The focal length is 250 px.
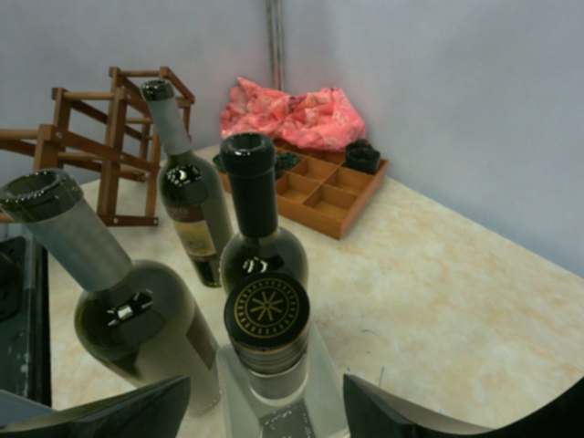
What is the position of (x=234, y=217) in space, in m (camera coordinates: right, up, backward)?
(-0.123, 0.003, -0.538)

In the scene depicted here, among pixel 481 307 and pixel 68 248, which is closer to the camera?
pixel 68 248

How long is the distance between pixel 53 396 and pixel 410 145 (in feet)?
2.398

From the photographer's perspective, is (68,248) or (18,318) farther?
(18,318)

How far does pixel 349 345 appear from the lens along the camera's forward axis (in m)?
0.341

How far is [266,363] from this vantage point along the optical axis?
81mm

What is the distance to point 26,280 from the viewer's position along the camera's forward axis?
42.3 cm

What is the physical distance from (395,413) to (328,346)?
0.303 m

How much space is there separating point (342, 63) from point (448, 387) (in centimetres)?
68.6

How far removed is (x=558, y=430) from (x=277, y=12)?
3.057ft

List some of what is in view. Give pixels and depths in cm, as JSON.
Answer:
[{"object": "dark green wine bottle", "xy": [203, 217], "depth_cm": 30.9}, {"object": "brown wooden wine rack", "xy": [52, 159], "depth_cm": 31.5}, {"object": "crumpled pink sheet", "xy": [322, 118], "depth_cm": 61.8}]

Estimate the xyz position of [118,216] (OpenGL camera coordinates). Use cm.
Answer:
(-28.3, 0.4, -41.3)

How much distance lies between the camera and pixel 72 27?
535 mm

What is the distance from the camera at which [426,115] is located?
52.8 cm

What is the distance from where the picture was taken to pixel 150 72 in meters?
0.535

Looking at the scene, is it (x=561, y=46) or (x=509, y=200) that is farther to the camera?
(x=509, y=200)

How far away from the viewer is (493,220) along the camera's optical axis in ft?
1.661

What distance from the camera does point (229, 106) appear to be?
2.511 feet
